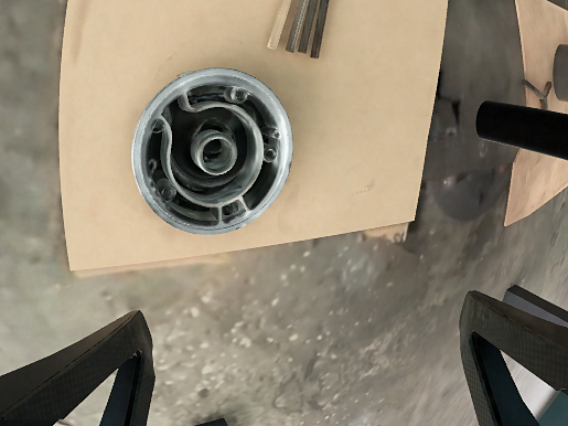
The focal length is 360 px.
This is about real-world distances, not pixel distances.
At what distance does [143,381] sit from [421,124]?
0.343 meters

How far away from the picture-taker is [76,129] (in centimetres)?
20.2

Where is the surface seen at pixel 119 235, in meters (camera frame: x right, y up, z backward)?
(-0.117, -0.017, -0.239)

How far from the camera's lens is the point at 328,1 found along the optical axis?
0.245 m

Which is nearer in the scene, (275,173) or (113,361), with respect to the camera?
(113,361)

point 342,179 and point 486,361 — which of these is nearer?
point 486,361

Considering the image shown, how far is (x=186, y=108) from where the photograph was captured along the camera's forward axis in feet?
0.668

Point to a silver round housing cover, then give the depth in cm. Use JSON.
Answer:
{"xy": [226, 124], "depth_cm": 24.1}

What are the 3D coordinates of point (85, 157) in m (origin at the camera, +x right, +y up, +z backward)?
(-0.131, 0.035, -0.211)

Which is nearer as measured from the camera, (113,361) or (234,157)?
(113,361)

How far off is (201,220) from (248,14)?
14.8 centimetres

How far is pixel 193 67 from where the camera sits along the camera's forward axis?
22.6 centimetres

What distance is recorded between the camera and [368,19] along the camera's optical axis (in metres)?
0.276

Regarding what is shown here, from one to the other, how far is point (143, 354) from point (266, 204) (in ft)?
0.545

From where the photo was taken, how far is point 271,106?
229mm

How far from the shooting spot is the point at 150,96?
21.9cm

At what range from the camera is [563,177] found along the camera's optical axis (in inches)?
24.41

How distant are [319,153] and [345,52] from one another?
0.089 metres
